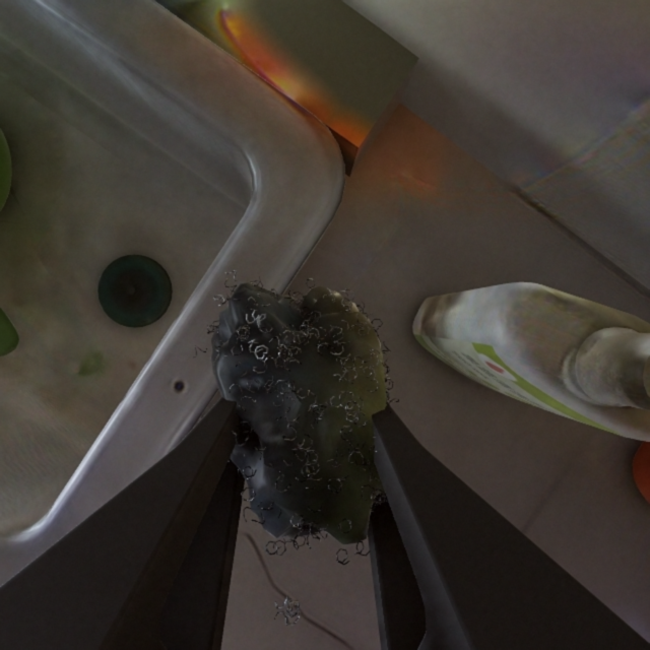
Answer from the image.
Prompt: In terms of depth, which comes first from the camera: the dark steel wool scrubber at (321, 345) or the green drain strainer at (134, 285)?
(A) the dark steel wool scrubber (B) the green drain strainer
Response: A

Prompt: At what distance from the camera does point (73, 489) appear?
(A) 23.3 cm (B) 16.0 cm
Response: A

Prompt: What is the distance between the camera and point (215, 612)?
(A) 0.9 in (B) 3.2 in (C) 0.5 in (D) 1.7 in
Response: B

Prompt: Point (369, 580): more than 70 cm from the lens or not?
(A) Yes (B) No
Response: B

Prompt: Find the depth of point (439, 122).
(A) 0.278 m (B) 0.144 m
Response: A

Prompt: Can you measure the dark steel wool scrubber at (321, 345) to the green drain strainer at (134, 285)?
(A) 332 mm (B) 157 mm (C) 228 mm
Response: A

